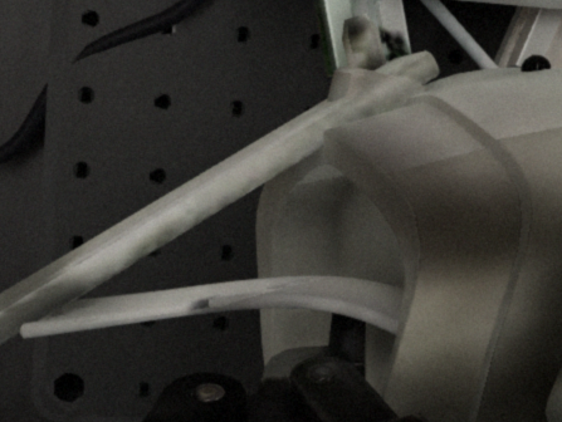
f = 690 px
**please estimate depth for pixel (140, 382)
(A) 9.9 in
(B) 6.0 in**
A

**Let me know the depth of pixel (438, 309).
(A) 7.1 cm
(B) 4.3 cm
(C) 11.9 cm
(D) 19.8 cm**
C

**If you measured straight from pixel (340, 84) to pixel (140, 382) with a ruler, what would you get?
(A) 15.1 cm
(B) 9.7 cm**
A

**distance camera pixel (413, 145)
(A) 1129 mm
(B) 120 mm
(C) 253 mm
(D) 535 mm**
B

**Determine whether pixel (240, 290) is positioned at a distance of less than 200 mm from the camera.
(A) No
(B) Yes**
B

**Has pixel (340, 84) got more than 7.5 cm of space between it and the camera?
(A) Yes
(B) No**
A

